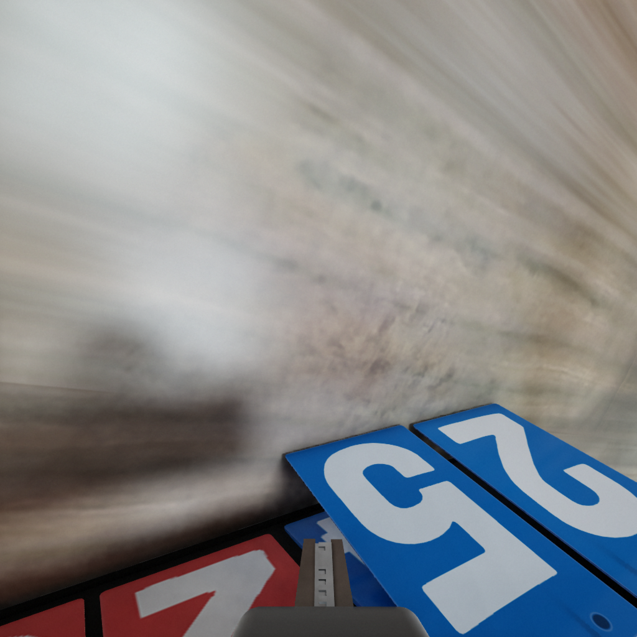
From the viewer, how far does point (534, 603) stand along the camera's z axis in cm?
15.3

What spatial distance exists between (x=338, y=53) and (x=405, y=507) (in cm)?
19.5

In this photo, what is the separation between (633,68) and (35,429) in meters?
0.364

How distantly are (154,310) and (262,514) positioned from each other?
135 mm

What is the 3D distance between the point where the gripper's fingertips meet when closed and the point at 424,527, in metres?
0.069

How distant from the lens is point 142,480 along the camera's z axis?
18.8 cm

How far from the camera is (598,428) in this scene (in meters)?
0.429

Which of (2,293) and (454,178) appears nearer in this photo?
(2,293)

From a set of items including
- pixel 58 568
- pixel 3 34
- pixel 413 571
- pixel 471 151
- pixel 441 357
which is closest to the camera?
pixel 3 34

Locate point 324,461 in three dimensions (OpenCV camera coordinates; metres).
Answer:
(0.003, 0.075, 0.220)

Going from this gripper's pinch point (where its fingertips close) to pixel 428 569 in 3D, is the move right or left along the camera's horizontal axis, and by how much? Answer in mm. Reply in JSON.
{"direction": "right", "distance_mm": 41}

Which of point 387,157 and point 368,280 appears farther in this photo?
point 368,280

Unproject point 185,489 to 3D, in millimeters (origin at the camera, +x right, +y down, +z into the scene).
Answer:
(-63, 82, 202)

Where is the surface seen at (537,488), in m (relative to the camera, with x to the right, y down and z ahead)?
(0.114, 0.088, 0.219)

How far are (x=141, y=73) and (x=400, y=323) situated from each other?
163 millimetres

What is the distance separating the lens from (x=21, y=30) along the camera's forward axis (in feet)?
0.386

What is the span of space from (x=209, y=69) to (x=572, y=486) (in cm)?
25.7

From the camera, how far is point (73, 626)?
0.545 feet

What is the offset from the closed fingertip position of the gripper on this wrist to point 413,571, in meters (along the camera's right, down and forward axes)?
(0.035, 0.021, 0.028)

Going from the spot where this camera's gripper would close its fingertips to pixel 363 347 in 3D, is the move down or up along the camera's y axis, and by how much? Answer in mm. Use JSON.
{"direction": "up", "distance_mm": 60}

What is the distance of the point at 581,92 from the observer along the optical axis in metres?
0.238

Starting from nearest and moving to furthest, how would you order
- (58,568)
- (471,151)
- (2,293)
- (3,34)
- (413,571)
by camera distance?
(3,34) < (2,293) < (413,571) < (58,568) < (471,151)

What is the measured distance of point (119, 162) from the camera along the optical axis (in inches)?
5.52

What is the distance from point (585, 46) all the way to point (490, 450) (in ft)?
0.751

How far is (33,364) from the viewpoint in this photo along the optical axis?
150mm

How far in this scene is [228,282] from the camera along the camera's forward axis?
0.175 meters
